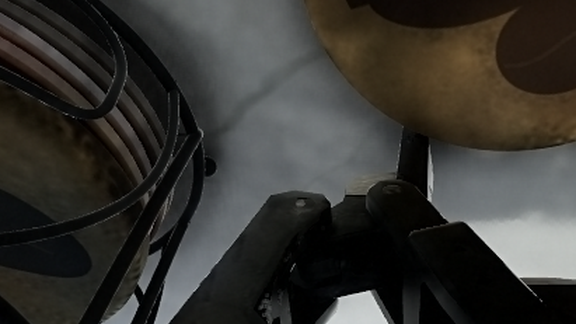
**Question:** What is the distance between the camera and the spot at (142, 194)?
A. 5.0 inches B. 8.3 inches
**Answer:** A

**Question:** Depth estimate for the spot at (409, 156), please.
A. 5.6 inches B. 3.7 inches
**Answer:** A

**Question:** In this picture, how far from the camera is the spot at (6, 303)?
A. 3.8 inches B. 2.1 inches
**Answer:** A

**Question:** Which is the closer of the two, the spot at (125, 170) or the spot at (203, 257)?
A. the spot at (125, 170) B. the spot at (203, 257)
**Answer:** A

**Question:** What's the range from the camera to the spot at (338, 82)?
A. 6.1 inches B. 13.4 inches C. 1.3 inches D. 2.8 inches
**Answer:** A

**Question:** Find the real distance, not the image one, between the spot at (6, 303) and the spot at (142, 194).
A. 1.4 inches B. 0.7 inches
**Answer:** A

